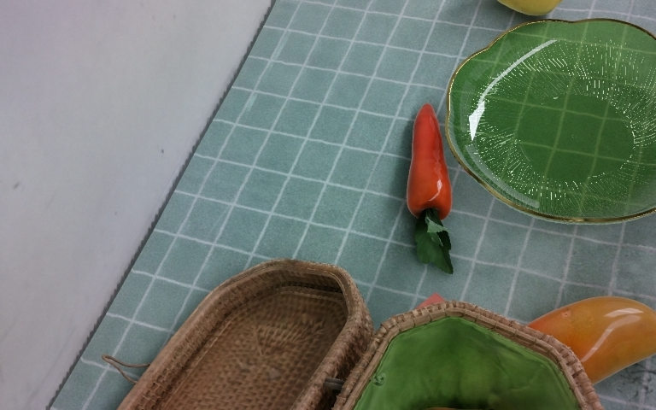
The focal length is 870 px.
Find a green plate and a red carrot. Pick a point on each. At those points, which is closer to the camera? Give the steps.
Green plate: pixel (545, 79), depth ≈ 86.8 cm
Red carrot: pixel (425, 167), depth ≈ 78.6 cm
Depths: 78.6 < 86.8
Answer: red carrot
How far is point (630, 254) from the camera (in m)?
0.744
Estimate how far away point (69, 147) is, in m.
0.700
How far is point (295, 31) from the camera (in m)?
0.964
